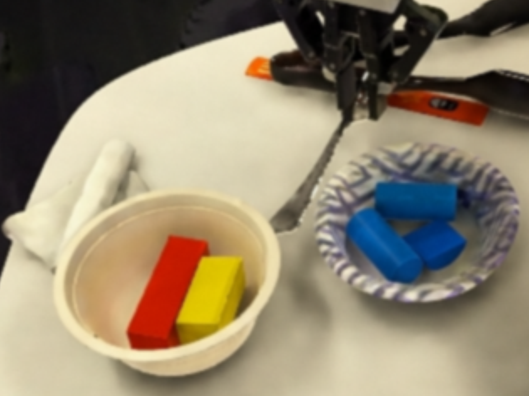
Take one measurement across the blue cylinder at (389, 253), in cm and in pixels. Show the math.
Real size ≈ 6.6 cm
Opposite edges: (353, 214), (414, 280)
Apparent size = sqrt((414 - 353)^2 + (280 - 214)^2) = 90 px
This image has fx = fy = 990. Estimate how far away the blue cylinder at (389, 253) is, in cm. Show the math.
Depth = focal length * real size / apparent size = 990 * 6.6 / 90 = 72.6 cm
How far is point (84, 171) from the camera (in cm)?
82.9
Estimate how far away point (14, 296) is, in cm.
74.6
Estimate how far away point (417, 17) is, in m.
0.705
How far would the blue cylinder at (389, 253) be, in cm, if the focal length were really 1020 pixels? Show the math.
Depth = focal length * real size / apparent size = 1020 * 6.6 / 90 = 74.8 cm
